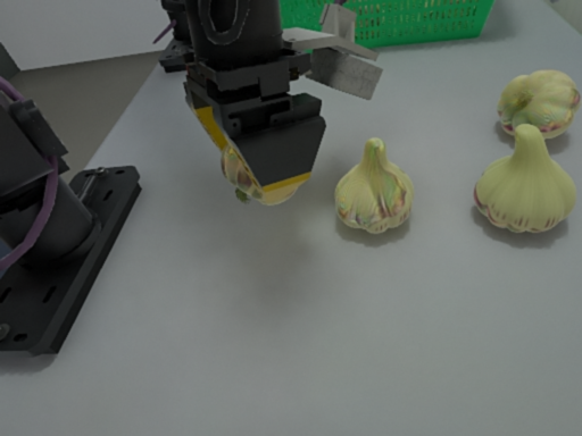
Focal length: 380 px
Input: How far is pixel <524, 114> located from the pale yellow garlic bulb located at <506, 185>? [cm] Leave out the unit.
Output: 10.5
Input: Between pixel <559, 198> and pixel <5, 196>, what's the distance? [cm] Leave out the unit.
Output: 38.1
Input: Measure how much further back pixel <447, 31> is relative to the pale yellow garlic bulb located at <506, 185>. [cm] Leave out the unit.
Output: 24.7
